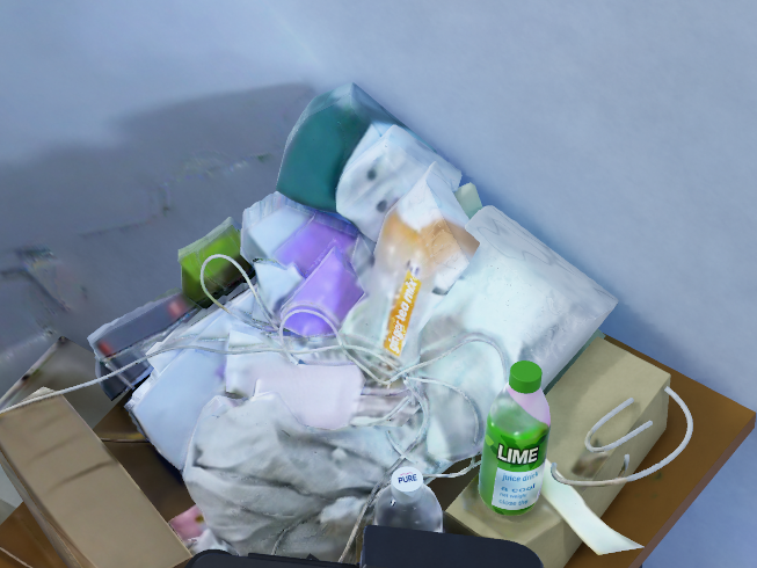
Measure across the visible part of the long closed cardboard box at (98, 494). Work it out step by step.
Real size ≈ 10.9 cm
Endpoints: (45, 535), (128, 473)
Apparent size = sqrt((128 - 45)^2 + (535 - 473)^2) = 104 px
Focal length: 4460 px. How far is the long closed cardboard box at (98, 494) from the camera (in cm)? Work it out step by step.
Depth = focal length * real size / apparent size = 4460 * 10.9 / 104 = 467.4 cm
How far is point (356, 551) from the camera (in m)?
4.351
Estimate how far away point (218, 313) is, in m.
4.569
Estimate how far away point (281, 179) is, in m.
4.647
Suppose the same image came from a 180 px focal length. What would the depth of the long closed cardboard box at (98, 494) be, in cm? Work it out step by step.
Depth = focal length * real size / apparent size = 180 * 10.9 / 104 = 18.9 cm
